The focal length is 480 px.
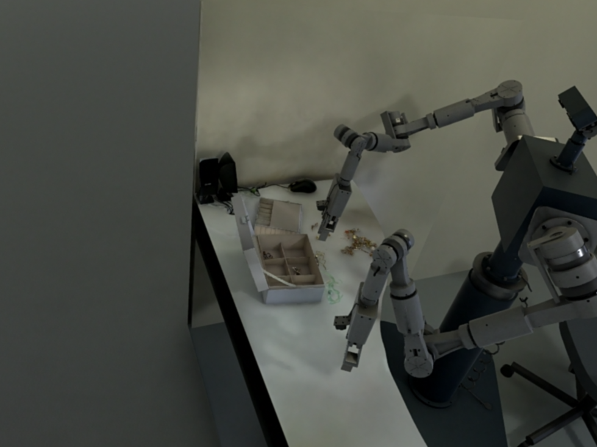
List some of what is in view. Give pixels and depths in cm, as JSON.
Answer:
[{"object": "black mouse", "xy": [309, 187], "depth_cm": 182.3}, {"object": "jewelry tray", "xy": [266, 229], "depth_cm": 159.6}, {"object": "jewelry box", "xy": [283, 249], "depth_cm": 155.4}]

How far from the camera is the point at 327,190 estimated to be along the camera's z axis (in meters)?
1.874

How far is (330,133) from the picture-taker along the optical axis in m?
1.789

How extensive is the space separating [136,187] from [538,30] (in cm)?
221.5

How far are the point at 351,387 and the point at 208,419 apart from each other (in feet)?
2.869

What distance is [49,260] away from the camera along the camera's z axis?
92.16 inches

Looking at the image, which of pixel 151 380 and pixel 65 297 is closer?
pixel 151 380

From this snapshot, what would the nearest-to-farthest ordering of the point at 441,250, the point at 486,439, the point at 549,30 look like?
the point at 486,439, the point at 549,30, the point at 441,250

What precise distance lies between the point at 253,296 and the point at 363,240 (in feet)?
1.532

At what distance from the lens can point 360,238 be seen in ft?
5.504

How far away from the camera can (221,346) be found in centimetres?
211.9

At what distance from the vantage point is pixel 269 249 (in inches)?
60.74

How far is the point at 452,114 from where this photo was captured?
1526mm

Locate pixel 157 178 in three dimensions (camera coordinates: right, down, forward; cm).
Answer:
(-87.8, -28.2, 300.2)

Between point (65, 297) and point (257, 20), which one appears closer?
point (257, 20)

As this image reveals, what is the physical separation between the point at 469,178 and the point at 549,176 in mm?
1120

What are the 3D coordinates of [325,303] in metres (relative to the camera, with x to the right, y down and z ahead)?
(0.080, 0.234, 1.415)

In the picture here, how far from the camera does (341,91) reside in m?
1.688
